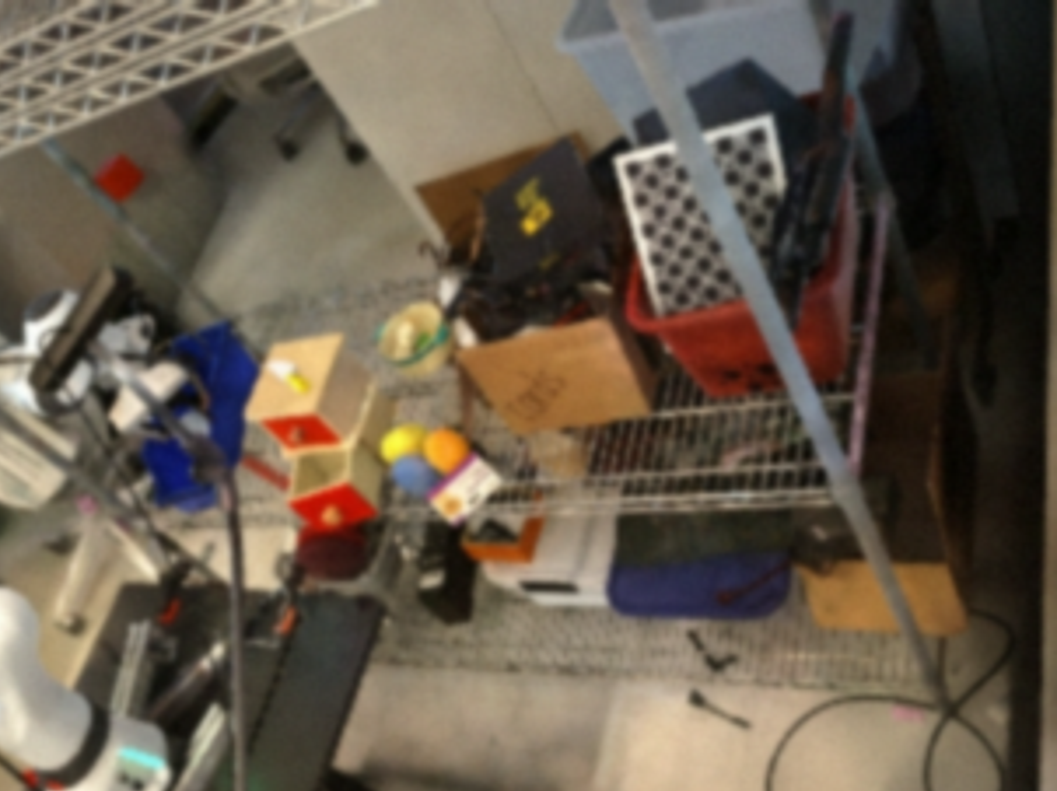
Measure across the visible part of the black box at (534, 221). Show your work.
Real span ≈ 16.4 cm
Opposite edges: (490, 251), (590, 184)
Apparent span = √((590 − 490)² + (251 − 184)²) = 120 px
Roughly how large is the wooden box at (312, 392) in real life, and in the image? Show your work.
Real span ≈ 20.8 cm
Opposite edges: (291, 454), (333, 336)
Apparent span = √((333 − 291)² + (454 − 336)²) = 125 px
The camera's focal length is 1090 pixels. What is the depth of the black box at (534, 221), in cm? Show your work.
Distance = focal length × real span / apparent span = 1090 × 16.4 / 120 = 149.0 cm
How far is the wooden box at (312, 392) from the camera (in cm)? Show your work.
Distance = focal length × real span / apparent span = 1090 × 20.8 / 125 = 181.4 cm
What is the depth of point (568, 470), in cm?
212.9
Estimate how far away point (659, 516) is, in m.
1.90
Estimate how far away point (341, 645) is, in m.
1.61
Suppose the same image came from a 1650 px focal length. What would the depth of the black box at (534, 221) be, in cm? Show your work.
Distance = focal length × real span / apparent span = 1650 × 16.4 / 120 = 225.5 cm
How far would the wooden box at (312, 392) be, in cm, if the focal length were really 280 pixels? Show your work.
Distance = focal length × real span / apparent span = 280 × 20.8 / 125 = 46.6 cm
